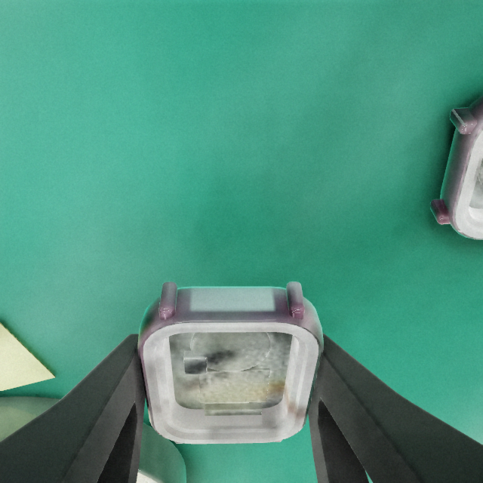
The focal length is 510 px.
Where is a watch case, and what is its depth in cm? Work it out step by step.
Pixel: (204, 371)
Edge pixels: (139, 362), (319, 362)
Size in the image = 319 − 139 = 180 px
Actual size ≈ 3.5 cm
Depth = focal length × actual size / size in the image = 510 × 3.5 / 180 = 9.9 cm
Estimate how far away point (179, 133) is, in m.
0.114
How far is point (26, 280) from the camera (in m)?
0.143
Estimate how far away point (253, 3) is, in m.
0.097
